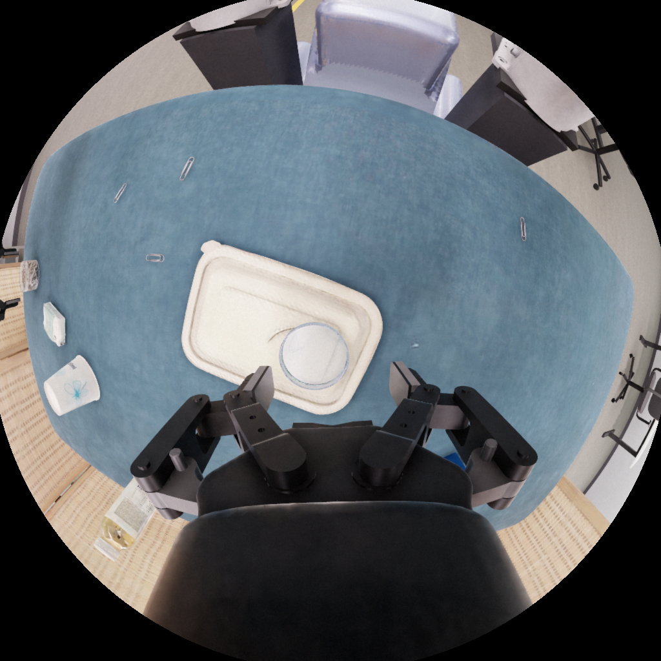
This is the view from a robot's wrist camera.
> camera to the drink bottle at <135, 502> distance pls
Somewhere near 202 millimeters.
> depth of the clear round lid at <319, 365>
I'd say 210 millimeters.
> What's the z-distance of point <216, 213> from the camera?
Its depth is about 182 millimeters.
